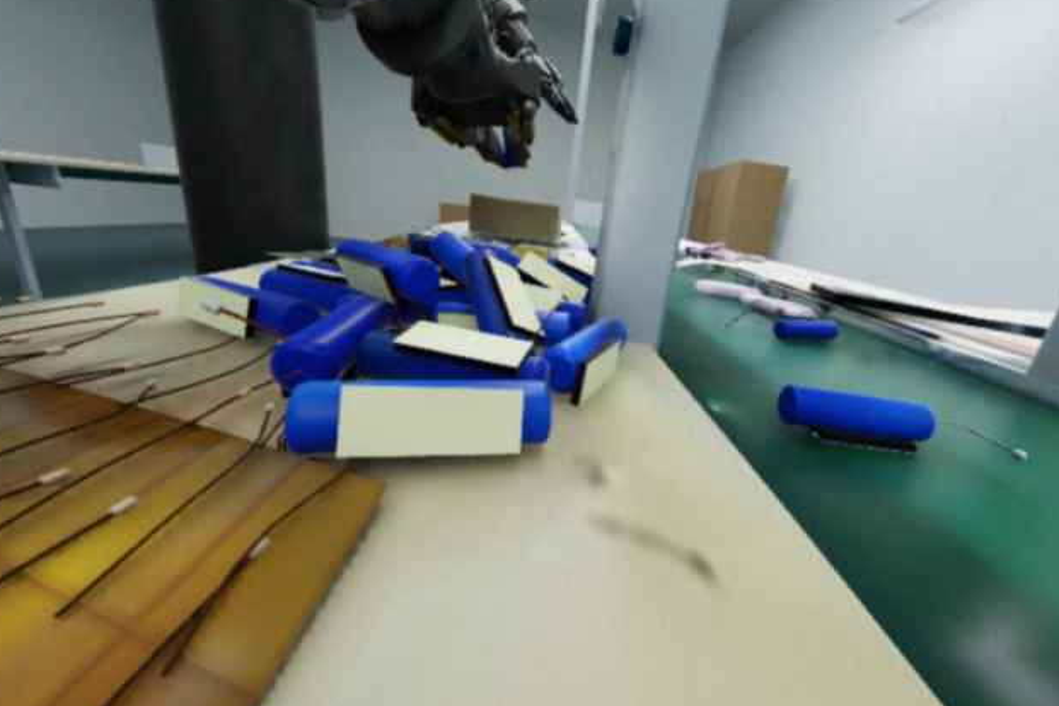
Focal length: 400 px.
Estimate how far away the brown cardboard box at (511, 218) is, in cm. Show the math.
True size ≈ 16.1 cm
Opposite edges: (469, 212), (560, 225)
Size in pixels = √((560 - 469)² + (225 - 212)²) = 92 px
Depth = focal length · true size / size in pixels = 400 · 16.1 / 92 = 70.0 cm
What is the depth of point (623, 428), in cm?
14.2
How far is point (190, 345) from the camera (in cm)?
16.3
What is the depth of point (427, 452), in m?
0.103
